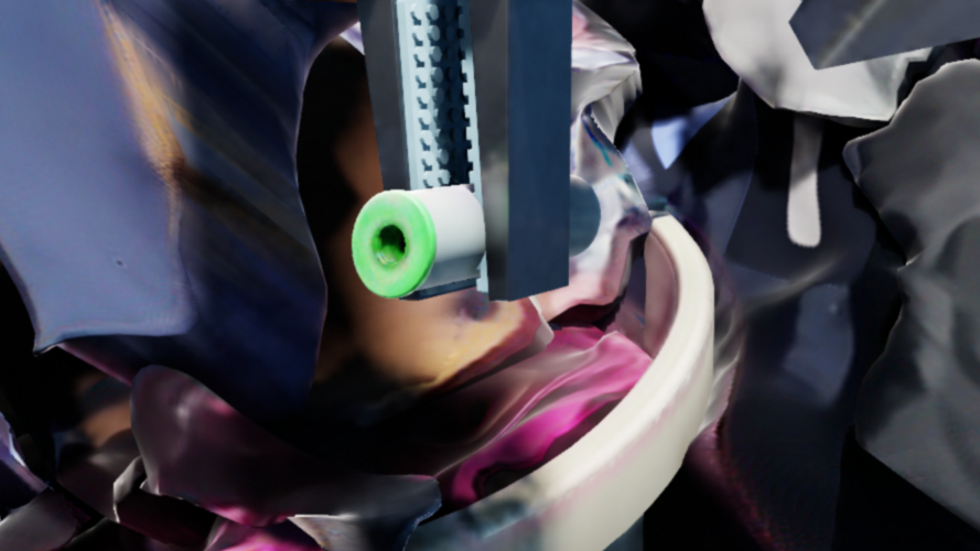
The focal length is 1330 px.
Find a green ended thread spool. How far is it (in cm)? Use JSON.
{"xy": [448, 224], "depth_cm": 25.0}
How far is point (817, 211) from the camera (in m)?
0.50
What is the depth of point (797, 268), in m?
0.50
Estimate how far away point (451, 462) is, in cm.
44.0
